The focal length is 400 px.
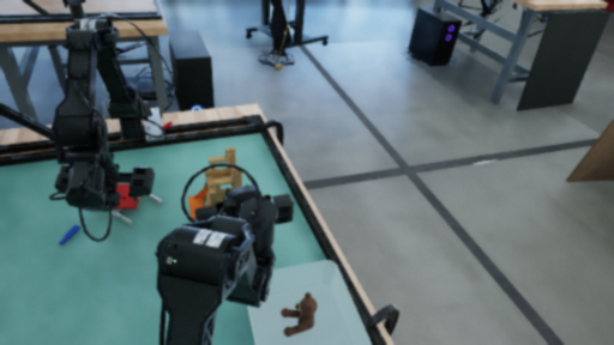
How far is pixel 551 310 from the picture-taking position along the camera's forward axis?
1856 millimetres

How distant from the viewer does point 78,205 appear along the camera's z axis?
70.4 cm

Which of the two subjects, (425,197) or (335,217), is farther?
(425,197)

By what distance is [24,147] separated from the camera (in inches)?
42.67

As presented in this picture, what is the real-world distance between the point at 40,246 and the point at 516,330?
1.82 metres

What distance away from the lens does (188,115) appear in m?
1.32

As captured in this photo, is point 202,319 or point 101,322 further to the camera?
point 101,322

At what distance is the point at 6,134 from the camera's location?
1149 mm

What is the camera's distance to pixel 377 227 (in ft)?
7.19

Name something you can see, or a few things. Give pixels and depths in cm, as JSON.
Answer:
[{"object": "teddy", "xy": [304, 313], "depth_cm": 71.8}]

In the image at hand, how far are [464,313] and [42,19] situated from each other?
232.8 cm

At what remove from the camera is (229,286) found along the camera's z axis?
41.7 cm

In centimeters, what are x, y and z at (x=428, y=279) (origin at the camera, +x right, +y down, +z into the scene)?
(58.6, 51.7, 193.7)

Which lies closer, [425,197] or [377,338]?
[377,338]

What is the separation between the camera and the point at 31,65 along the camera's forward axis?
2.17 meters

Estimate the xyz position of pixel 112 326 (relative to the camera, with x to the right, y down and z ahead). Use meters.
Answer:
(-0.350, 0.277, 0.723)

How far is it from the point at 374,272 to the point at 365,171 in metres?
0.80

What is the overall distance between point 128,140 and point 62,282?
46.9 cm
